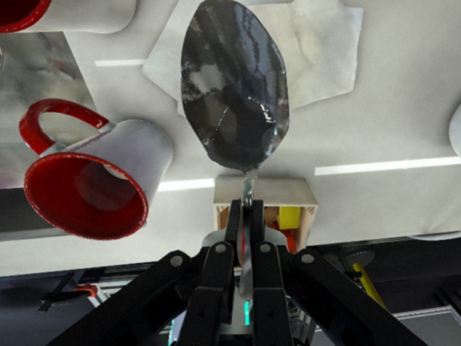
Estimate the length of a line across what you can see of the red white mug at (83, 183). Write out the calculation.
Physical size ≈ 12.1 cm
Endpoints: (70, 233), (102, 115)
Apparent size = sqrt((102 - 70)^2 + (233 - 115)^2) = 122 px
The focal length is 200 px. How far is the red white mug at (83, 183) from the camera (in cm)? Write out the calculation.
Depth = focal length * physical size / apparent size = 200 * 12.1 / 122 = 19.8 cm
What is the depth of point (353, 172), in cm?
31.2
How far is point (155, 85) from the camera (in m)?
0.225
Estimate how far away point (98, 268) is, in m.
0.419
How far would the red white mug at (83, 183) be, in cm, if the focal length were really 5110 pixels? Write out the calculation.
Depth = focal length * physical size / apparent size = 5110 * 12.1 / 122 = 506.8 cm
